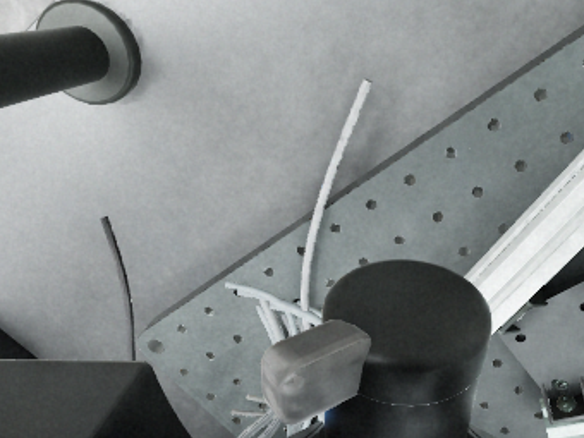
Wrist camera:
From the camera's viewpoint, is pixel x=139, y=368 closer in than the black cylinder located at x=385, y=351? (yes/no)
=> Yes.
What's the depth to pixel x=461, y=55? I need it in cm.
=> 24.1 cm.
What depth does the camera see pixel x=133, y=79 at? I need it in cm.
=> 28.7 cm.
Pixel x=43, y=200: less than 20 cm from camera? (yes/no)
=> No.
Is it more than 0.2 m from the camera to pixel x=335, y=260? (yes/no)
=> Yes.
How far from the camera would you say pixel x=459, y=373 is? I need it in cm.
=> 10.4 cm.
